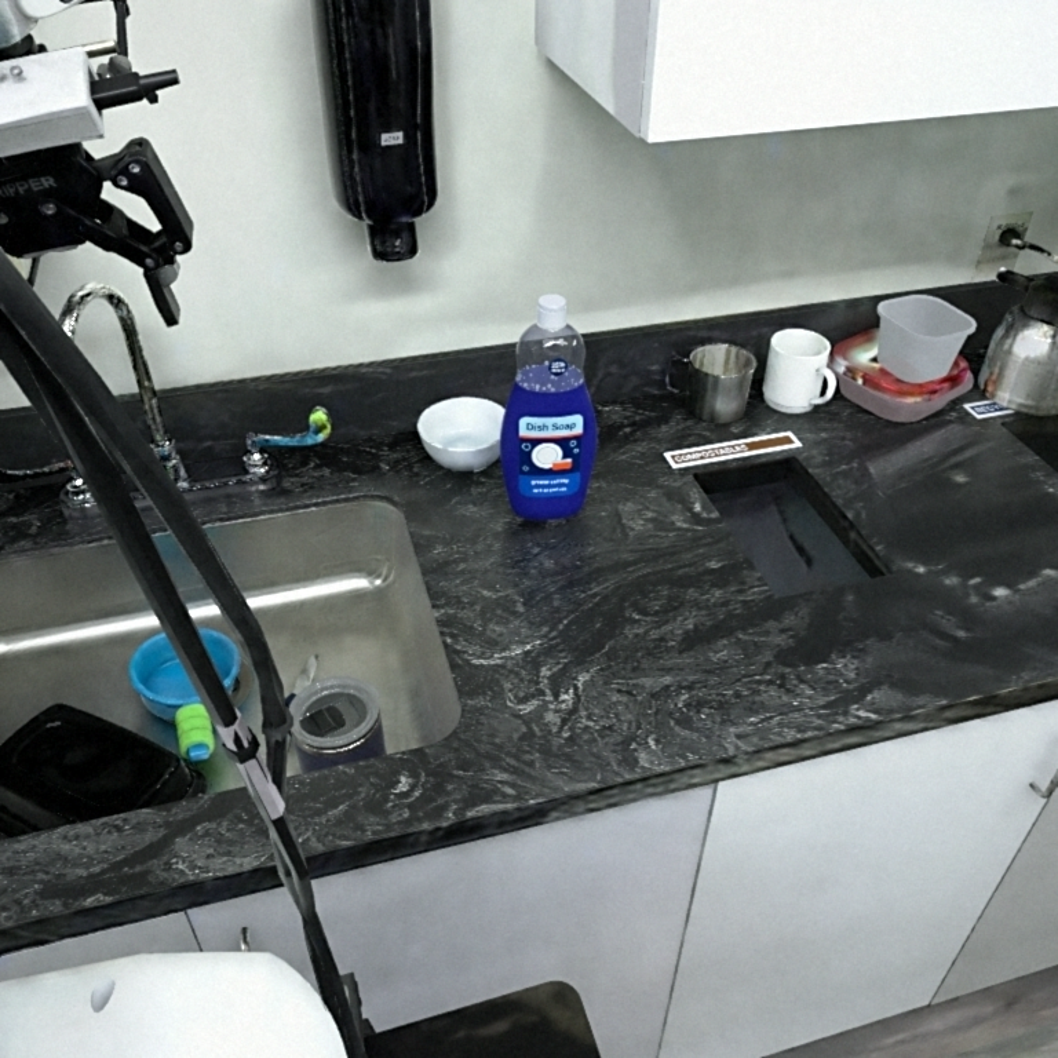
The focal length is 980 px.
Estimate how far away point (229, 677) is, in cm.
111.4
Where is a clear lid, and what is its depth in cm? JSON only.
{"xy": [318, 706], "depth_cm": 99.5}
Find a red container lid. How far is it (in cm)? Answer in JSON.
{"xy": [843, 357], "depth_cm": 136.3}
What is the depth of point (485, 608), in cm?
104.5
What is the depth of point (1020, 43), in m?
0.854
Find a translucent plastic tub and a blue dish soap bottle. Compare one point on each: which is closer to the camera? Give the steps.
Translucent plastic tub: pixel (936, 335), depth ≈ 134.7 cm
Blue dish soap bottle: pixel (554, 382), depth ≈ 103.4 cm
Comparison: 103.4 < 134.7
Answer: blue dish soap bottle
